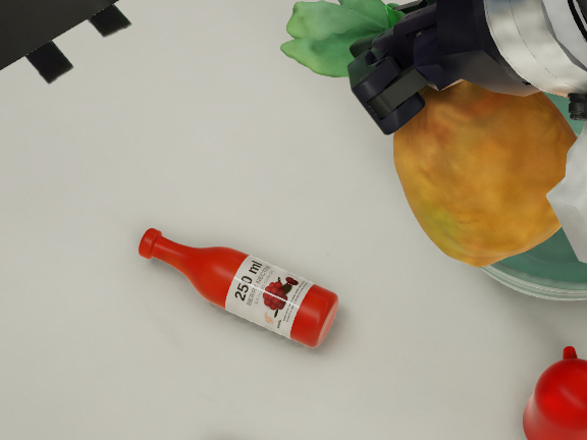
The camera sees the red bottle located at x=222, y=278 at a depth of 1.25 m.
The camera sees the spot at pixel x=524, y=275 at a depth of 1.19 m.
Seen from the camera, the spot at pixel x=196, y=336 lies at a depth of 1.27 m.
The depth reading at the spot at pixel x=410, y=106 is 1.05 m.
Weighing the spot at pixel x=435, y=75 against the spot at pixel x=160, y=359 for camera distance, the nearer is the spot at pixel x=435, y=75.
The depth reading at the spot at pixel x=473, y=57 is 1.00 m.
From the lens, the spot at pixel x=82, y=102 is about 1.34 m away.
